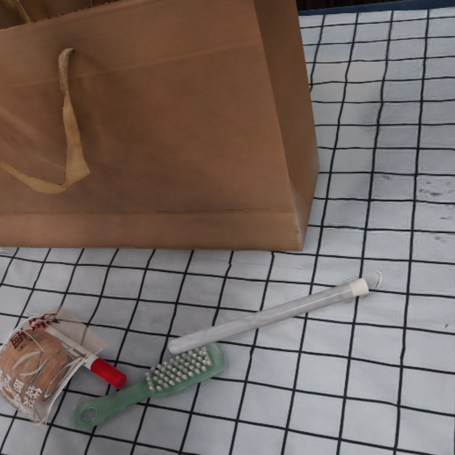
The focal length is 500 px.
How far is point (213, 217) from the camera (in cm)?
52.5
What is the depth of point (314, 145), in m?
0.563
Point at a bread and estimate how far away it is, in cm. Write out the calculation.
Location: (69, 341)
Edge pixels: (9, 404), (80, 321)
Span in the image = √((80 − 9)² + (404 − 321)²) = 109 px
Actual span ≈ 10.9 cm
Distance from the camera = focal length × actual span ÷ span in the image = 500 × 10.9 ÷ 109 = 50.0 cm
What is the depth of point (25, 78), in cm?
38.0
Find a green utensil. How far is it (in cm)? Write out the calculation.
Location: (187, 377)
Edge pixels: (74, 418), (224, 354)
Span in the image = √((224 − 74)² + (418 − 354)²) = 163 px
Actual span ≈ 16.6 cm
Distance from the camera = focal length × actual span ÷ span in the image = 500 × 16.6 ÷ 163 = 50.9 cm
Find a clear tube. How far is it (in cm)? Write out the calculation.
Location: (294, 308)
Edge pixels: (169, 348), (350, 290)
Span in the image = √((350 − 169)² + (348 − 290)²) = 190 px
Actual span ≈ 19.2 cm
Distance from the camera = focal length × actual span ÷ span in the image = 500 × 19.2 ÷ 190 = 50.5 cm
